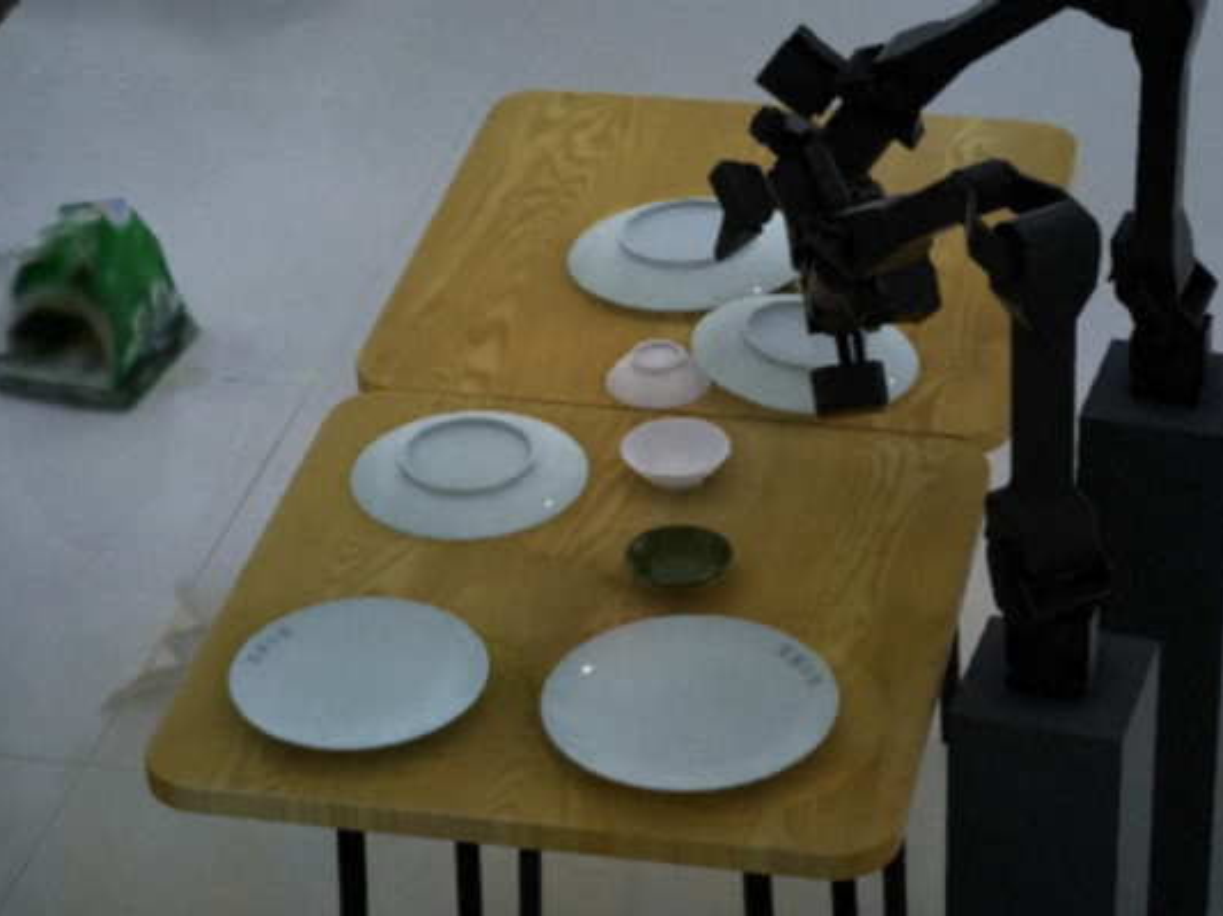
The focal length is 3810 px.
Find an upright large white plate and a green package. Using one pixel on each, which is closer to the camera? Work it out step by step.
Upright large white plate: at (625, 703), depth: about 299.2 cm
Green package: at (60, 281), depth: about 468.3 cm
Depths: 299.2 < 468.3
Answer: upright large white plate
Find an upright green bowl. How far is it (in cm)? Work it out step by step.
Location: (694, 556)
Edge pixels: (624, 560), (731, 560)
Size in the image = 731 - 624 = 107 px
Actual size: about 8.9 cm
Distance from the camera = focal length * actual size / size in the image = 3810 * 8.9 / 107 = 316.9 cm
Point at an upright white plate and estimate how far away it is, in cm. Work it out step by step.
Location: (393, 676)
Edge pixels: (229, 673), (488, 673)
Size in the image = 488 - 229 = 259 px
Actual size: about 20.6 cm
Distance from the camera = focal length * actual size / size in the image = 3810 * 20.6 / 259 = 303.0 cm
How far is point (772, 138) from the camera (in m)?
3.41
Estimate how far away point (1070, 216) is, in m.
2.83
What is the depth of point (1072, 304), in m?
2.86
